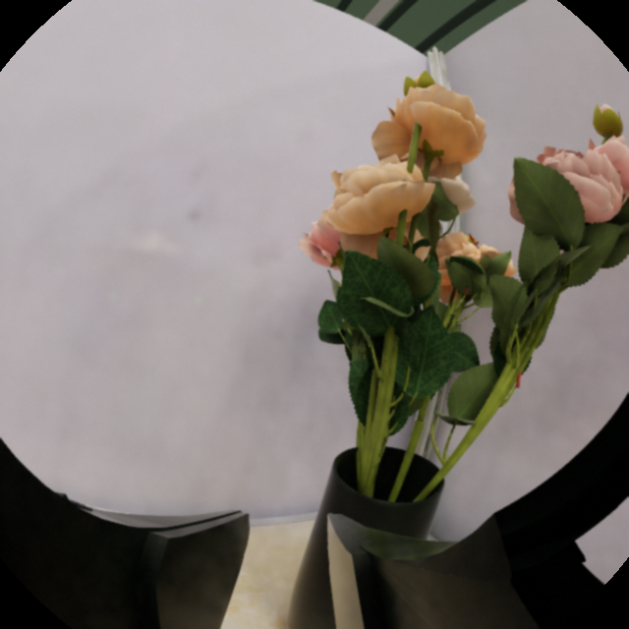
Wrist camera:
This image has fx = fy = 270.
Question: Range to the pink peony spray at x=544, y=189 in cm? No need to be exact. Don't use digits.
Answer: Nine centimetres.

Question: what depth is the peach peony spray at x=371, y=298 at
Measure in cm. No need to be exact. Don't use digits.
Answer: Twelve centimetres.

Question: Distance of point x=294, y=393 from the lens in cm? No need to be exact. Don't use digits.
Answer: Thirty-four centimetres.

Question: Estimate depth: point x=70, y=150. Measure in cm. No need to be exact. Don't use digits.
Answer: Twenty centimetres.

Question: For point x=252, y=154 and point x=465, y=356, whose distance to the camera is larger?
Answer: Point x=252, y=154.

